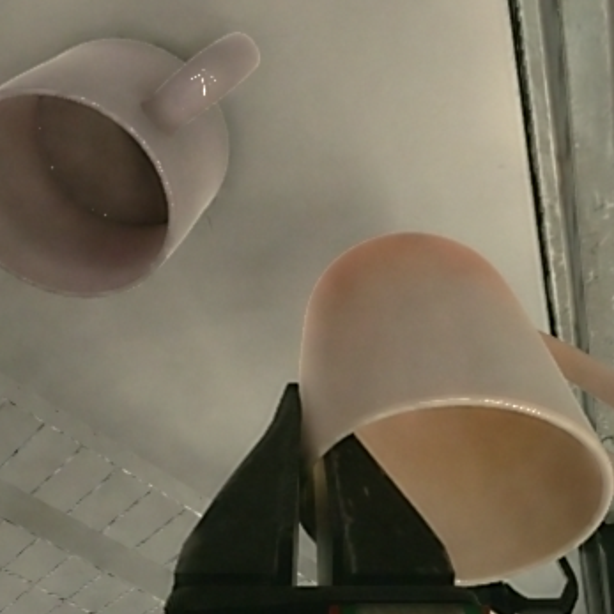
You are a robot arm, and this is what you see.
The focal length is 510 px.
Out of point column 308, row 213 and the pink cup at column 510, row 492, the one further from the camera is point column 308, row 213.
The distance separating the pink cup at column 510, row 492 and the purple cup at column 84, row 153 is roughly 24.7 cm.
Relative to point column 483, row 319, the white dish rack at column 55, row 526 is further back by 12.0 cm.
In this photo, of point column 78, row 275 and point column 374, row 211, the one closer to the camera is point column 78, row 275.
